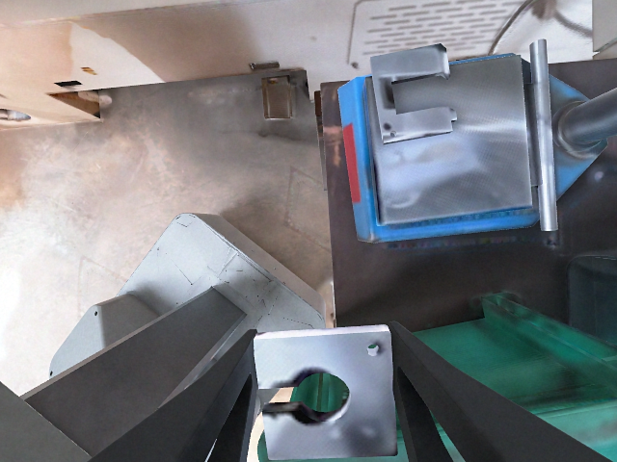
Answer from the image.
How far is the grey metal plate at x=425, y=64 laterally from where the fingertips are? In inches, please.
Maybe 2.9 inches right.
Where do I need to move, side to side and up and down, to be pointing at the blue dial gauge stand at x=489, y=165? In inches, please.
Slide 4.7 inches right and 1.5 inches up.
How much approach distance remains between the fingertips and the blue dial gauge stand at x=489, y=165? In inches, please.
Roughly 4.9 inches.
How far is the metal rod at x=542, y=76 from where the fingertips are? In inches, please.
9.6 inches away.
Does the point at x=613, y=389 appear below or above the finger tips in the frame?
The point at x=613, y=389 appears below the finger tips in the frame.
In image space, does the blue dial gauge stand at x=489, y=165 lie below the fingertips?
No.
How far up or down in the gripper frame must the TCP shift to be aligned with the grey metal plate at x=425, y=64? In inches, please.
Moving 3.9 inches up aligns it.
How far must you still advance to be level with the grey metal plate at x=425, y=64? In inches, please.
About 5.8 inches along the axis.
